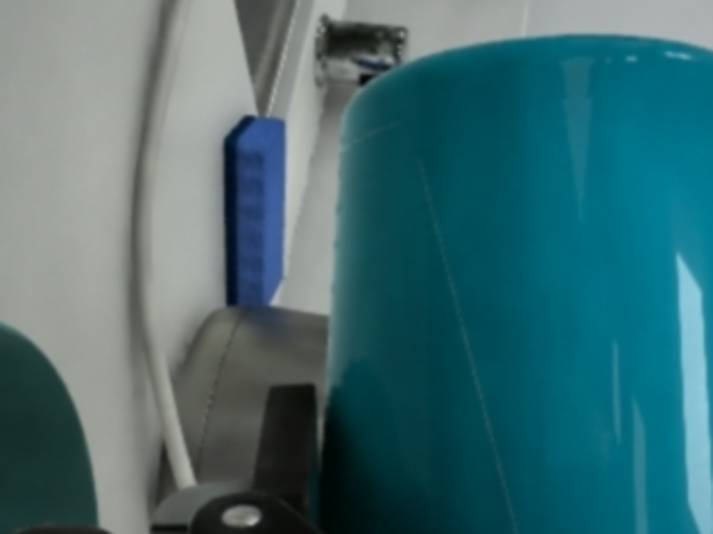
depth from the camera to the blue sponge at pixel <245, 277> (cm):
61.9
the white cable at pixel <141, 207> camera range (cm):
45.1
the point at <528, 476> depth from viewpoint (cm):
12.7
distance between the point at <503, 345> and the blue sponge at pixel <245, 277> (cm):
49.4
